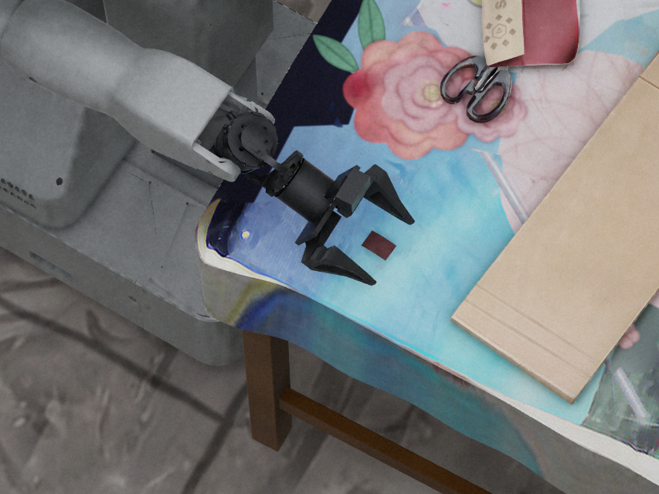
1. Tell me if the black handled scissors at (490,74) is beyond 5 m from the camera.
No.
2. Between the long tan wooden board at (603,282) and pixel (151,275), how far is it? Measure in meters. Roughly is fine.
0.8 m.
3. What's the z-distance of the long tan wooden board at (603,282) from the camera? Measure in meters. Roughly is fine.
3.1 m.
